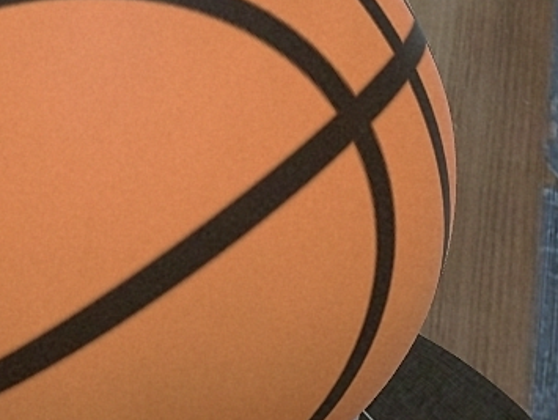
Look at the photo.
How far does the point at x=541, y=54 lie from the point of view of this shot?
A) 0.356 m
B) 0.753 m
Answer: A
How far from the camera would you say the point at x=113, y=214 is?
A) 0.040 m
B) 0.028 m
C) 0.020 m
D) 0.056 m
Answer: D
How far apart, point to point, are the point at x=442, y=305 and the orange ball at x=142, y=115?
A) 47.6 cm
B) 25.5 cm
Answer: B
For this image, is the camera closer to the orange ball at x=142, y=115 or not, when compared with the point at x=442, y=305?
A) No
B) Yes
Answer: B
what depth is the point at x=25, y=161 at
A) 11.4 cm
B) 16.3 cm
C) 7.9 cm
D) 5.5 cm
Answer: D
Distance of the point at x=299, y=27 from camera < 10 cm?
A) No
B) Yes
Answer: B
